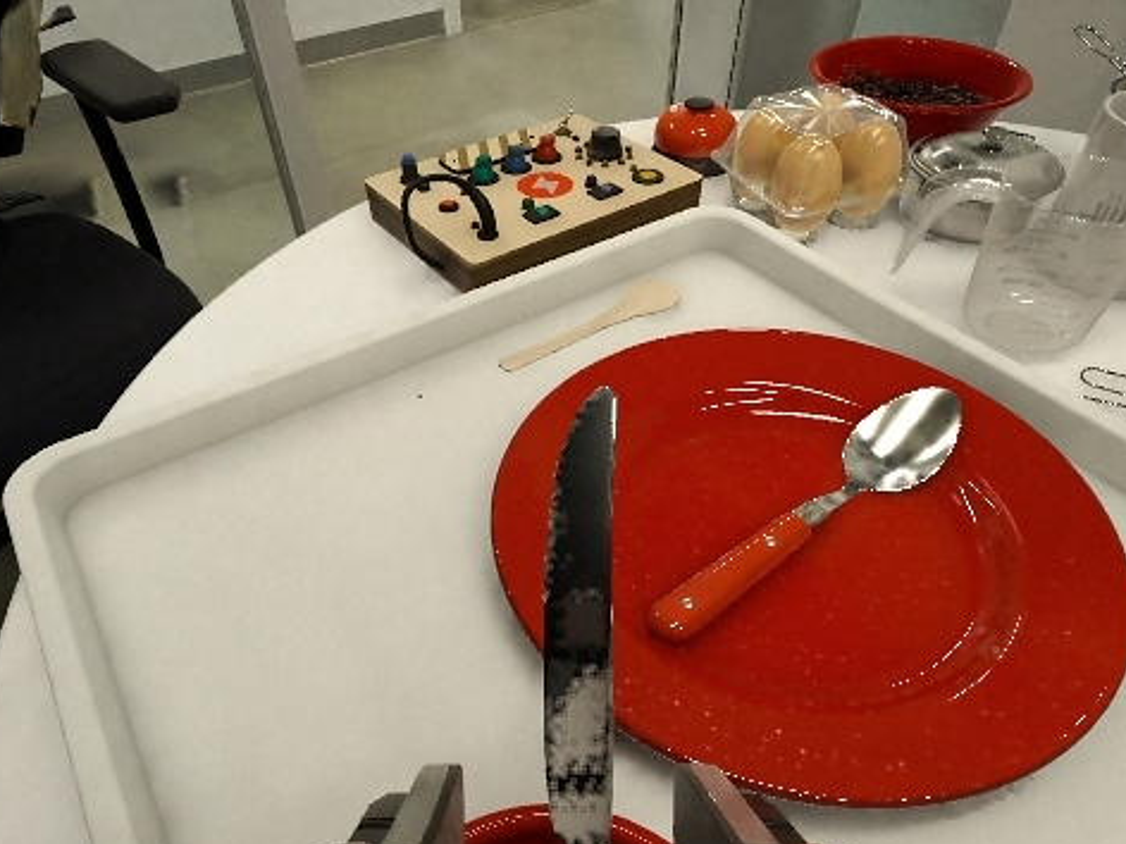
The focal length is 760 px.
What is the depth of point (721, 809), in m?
0.105
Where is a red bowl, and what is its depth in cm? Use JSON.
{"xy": [967, 63], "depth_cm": 62.1}
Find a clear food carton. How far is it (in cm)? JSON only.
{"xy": [783, 139], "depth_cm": 48.8}
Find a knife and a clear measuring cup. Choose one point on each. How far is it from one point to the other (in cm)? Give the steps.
Knife: at (588, 752), depth ~ 18.0 cm
Clear measuring cup: at (1084, 222), depth ~ 36.4 cm
Offset across the image ~ 31.8 cm
Depth offset = 36.4 - 18.0 = 18.4 cm
Total distance = sqrt(offset across the image**2 + depth offset**2) = sqrt(31.8**2 + 18.4**2) = 36.7 cm
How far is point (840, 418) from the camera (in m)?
0.386
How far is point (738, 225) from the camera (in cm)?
48.8
